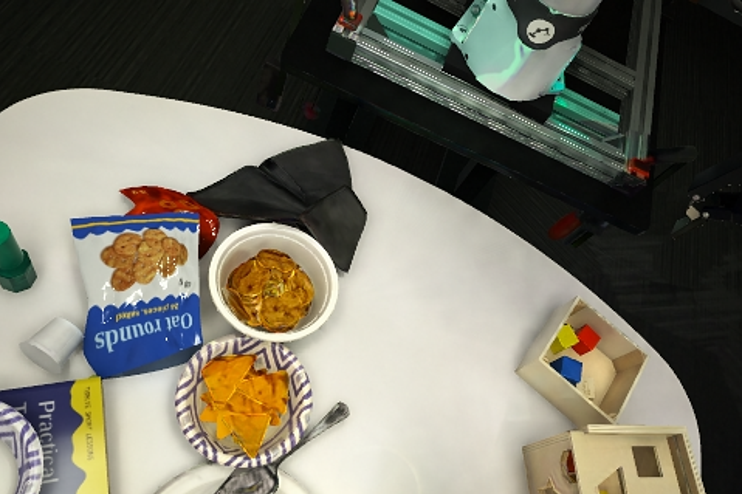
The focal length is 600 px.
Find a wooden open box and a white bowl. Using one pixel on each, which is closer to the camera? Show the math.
Wooden open box: at (629, 360), depth ≈ 85.1 cm
White bowl: at (318, 265), depth ≈ 75.3 cm
Comparison: 75.3 < 85.1
Closer to the camera: white bowl
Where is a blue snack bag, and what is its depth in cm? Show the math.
Pixel: (126, 270)
Opposite edges: (134, 215), (144, 372)
Size in the image = √((144 - 134)² + (372 - 215)²) = 157 px
True size ≈ 18.1 cm
Depth = focal length × true size / size in the image = 600 × 18.1 / 157 = 69.2 cm
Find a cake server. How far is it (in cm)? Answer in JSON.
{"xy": [242, 493], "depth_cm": 64.3}
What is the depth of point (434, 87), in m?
0.859
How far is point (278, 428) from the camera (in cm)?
69.6
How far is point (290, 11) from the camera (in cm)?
206.1
